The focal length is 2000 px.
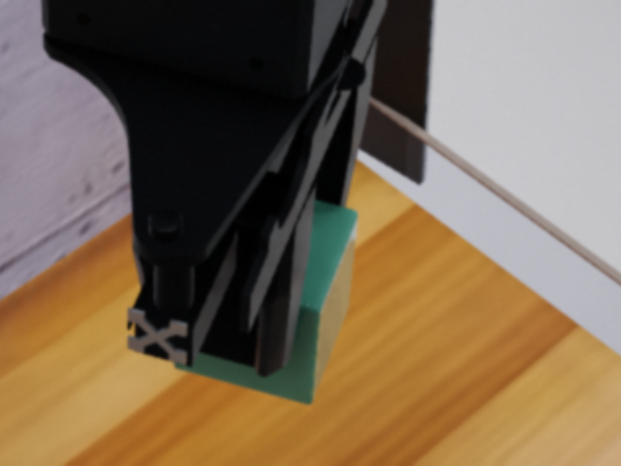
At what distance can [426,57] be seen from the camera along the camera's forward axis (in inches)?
21.44

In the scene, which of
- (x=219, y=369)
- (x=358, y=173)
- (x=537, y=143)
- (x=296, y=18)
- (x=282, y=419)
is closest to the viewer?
(x=296, y=18)

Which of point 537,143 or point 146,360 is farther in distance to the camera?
point 537,143

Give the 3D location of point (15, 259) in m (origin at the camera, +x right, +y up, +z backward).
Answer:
(-0.079, -0.007, -0.534)

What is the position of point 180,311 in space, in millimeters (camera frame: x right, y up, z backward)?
(-21, -13, -322)

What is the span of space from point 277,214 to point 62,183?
20.3 centimetres

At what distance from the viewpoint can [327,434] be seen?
1.700ft

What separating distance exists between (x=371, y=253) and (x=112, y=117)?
8.4 cm

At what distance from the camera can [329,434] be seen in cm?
51.8

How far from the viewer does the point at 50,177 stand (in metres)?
0.523

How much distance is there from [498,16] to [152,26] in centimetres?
136.7

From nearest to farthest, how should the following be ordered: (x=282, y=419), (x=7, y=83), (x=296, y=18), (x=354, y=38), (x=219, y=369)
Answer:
(x=296, y=18), (x=354, y=38), (x=219, y=369), (x=7, y=83), (x=282, y=419)

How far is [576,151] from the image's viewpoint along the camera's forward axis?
157.5cm

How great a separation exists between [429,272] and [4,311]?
0.385 feet

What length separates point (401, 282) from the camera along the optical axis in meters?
0.554

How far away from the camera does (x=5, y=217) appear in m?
0.519

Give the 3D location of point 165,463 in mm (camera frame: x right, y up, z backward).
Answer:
(-37, -59, -509)

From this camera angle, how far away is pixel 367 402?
52.6cm

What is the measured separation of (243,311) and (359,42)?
0.203 ft

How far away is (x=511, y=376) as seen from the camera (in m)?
0.535

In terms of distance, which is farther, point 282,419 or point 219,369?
point 282,419

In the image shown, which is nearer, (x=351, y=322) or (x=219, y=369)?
(x=219, y=369)
